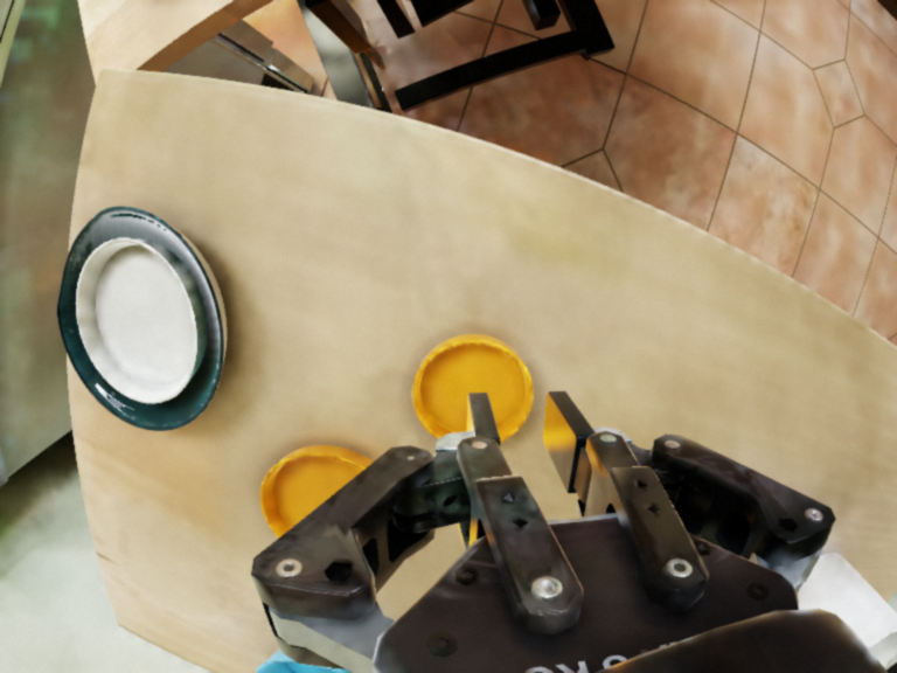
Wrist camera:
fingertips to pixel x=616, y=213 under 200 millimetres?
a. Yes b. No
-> a.
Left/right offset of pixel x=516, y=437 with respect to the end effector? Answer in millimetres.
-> Right by 14 millimetres.
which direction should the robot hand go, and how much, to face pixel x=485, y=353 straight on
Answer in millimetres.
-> Left by 5 millimetres; up by 5 millimetres.
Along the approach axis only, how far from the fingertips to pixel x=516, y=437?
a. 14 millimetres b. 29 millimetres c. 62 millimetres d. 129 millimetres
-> c.
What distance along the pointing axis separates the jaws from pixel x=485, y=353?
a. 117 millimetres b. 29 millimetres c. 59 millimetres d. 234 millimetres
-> c.
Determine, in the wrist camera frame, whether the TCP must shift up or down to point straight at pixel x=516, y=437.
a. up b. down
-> b.
